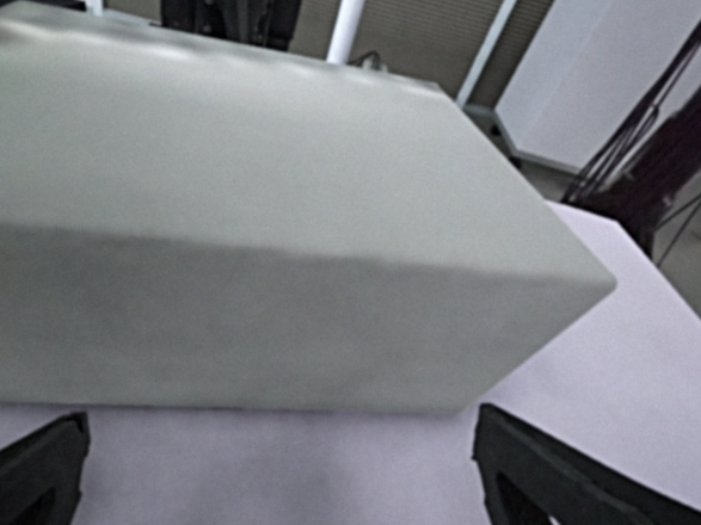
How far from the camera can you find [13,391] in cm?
10.8

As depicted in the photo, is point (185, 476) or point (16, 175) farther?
point (185, 476)

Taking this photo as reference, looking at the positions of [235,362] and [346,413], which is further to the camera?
[346,413]

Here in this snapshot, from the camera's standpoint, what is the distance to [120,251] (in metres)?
0.076

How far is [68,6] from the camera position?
0.367 meters

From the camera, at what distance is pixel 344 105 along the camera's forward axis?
15.4 centimetres

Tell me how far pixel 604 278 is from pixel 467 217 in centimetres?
3.8

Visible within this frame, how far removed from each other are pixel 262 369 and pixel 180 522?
0.046 meters

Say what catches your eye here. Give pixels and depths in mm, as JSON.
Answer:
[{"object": "grey-green box", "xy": [103, 171], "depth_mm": 83}]

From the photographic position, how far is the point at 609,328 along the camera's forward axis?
0.239m

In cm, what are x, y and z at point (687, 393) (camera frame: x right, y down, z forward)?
(16.0, 6.1, 22.0)

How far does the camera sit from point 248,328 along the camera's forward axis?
103 millimetres

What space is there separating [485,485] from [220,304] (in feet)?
0.238

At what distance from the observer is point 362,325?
11.0cm

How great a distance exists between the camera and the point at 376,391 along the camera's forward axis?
0.464 feet

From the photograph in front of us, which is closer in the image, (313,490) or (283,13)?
(313,490)

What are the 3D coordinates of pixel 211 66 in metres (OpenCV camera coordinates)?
(-0.061, -0.084, 0.147)

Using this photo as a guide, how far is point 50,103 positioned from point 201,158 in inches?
1.93
